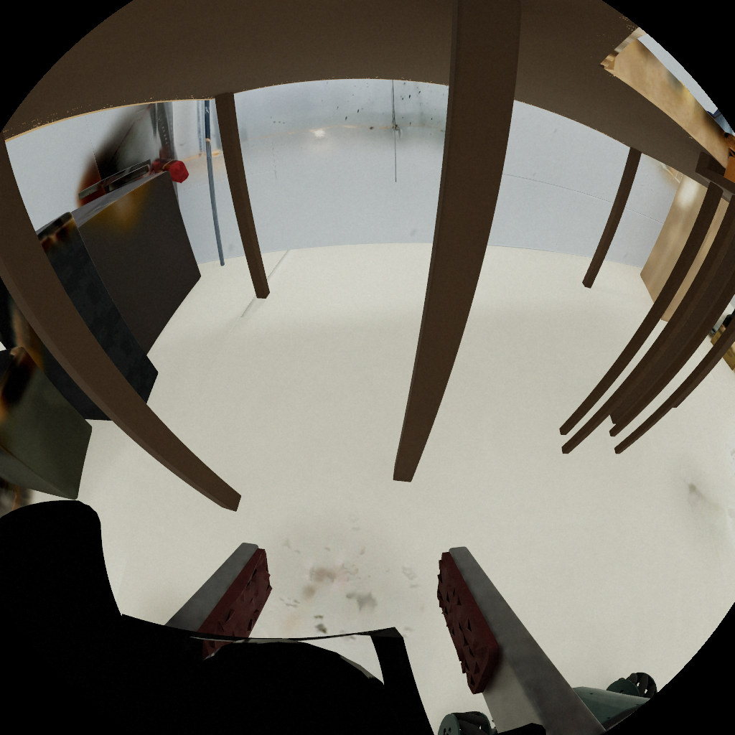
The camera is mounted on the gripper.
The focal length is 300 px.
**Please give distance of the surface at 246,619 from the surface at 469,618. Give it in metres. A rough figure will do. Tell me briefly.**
roughly 0.05 meters

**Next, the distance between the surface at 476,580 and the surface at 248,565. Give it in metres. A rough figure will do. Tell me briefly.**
Best guess: 0.06 meters.

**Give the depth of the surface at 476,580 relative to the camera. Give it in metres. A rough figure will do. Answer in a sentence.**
That's 0.05 meters.

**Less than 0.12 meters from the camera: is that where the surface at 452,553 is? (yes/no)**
yes

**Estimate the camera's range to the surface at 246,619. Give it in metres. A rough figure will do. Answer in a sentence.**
The surface at 246,619 sits about 0.05 meters away.

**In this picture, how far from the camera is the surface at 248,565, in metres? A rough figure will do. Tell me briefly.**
Maybe 0.06 meters.

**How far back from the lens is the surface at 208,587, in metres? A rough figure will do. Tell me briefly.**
Approximately 0.05 meters.

